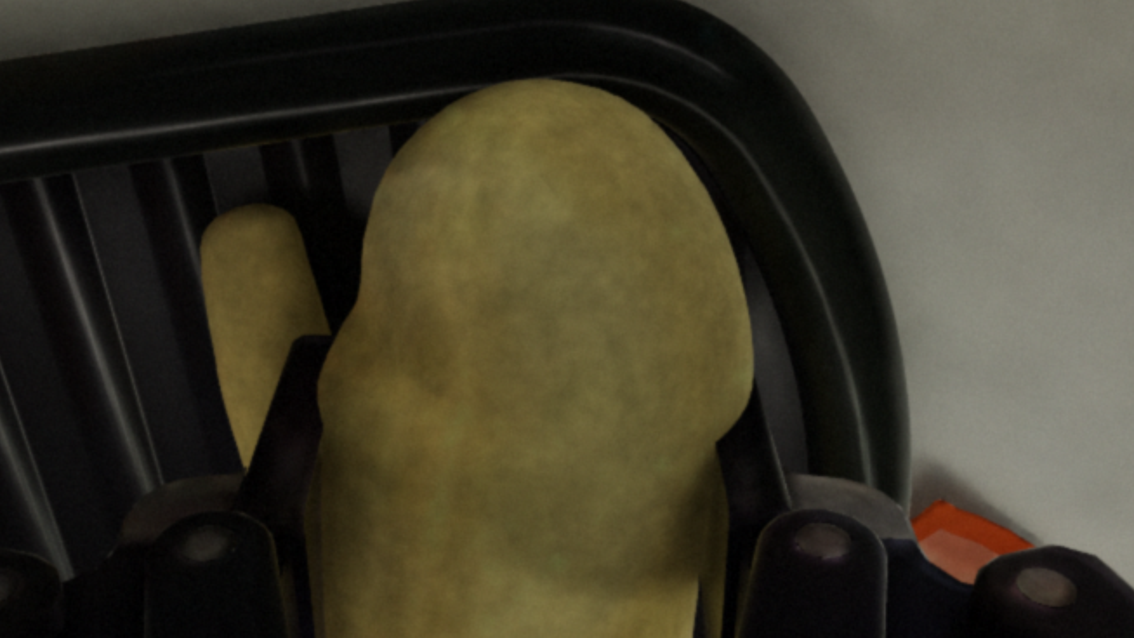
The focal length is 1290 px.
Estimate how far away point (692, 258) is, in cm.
13.1
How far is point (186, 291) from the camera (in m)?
0.179
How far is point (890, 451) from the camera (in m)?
0.171
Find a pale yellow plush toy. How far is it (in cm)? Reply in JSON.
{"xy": [504, 353], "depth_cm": 12.5}
